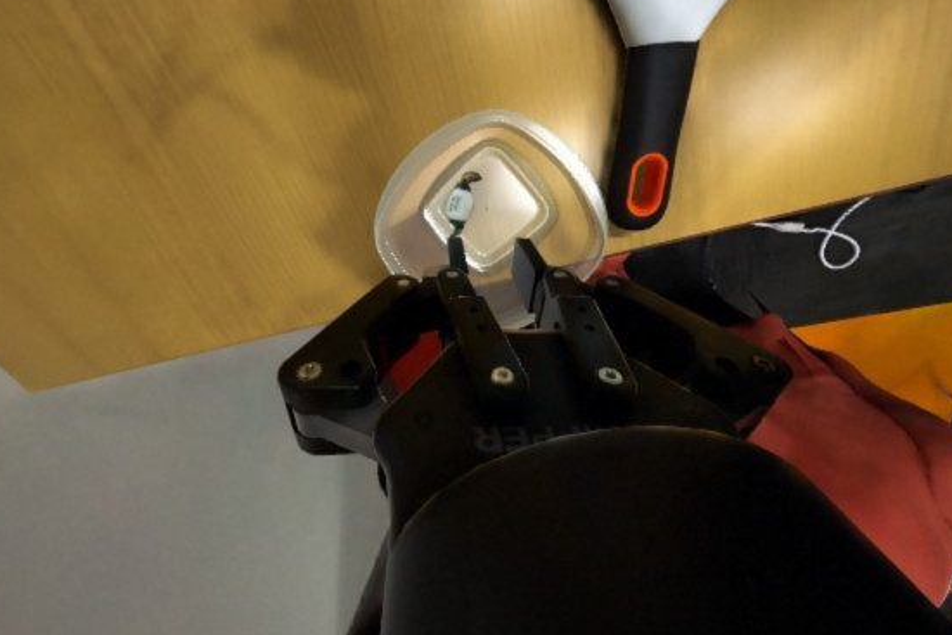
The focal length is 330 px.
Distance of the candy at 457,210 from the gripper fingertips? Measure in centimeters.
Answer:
Around 7.1 centimeters, I'd say.
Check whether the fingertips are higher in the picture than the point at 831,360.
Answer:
Yes.
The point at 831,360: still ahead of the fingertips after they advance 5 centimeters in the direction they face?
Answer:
Yes.
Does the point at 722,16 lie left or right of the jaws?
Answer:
I'd say right.
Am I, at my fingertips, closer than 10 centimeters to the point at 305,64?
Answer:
No.
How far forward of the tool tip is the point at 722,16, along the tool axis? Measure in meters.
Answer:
0.073 meters in the pointing direction.
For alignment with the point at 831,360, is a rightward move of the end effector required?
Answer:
Yes.
